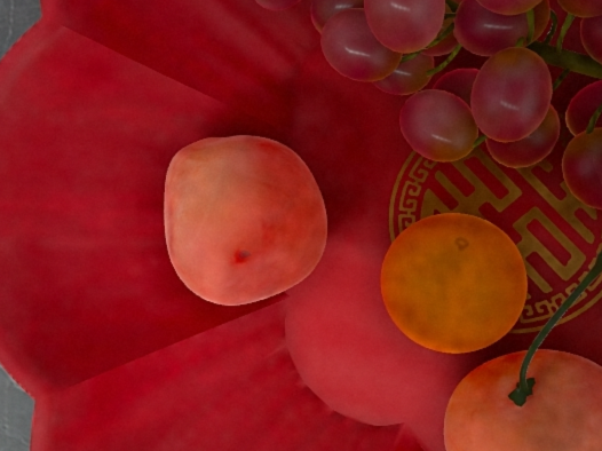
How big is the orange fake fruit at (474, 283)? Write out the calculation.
Physical size ~ 3.2 cm
Endpoints: (381, 283), (527, 283)
Size in pixels = 527 - 381 = 146 px
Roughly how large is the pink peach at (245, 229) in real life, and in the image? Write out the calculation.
Physical size ~ 4.0 cm
Endpoints: (238, 135), (252, 302)
Size in pixels = sqrt((252 - 238)**2 + (302 - 135)**2) = 168 px
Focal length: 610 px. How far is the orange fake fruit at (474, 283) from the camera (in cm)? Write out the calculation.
Depth = focal length * physical size / size in pixels = 610 * 3.2 / 146 = 13.4 cm
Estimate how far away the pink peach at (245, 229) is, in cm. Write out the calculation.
Depth = focal length * physical size / size in pixels = 610 * 4.0 / 168 = 14.5 cm
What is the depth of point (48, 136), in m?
0.150
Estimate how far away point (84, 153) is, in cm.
15.6
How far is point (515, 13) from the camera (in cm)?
10.8
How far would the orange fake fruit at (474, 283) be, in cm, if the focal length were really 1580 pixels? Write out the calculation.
Depth = focal length * physical size / size in pixels = 1580 * 3.2 / 146 = 34.6 cm
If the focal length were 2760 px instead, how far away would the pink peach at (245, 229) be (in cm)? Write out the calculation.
Depth = focal length * physical size / size in pixels = 2760 * 4.0 / 168 = 65.7 cm
